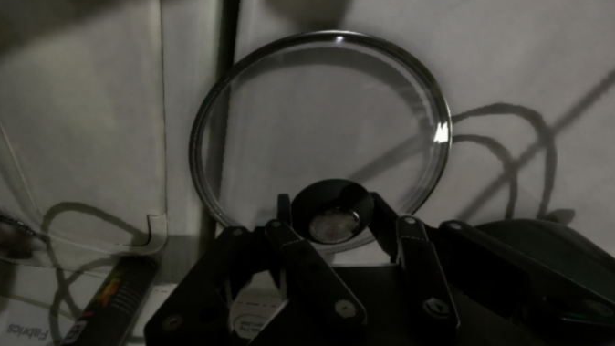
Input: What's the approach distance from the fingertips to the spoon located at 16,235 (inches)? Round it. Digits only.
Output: 2
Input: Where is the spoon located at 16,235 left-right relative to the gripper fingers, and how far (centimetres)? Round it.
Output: 28 left
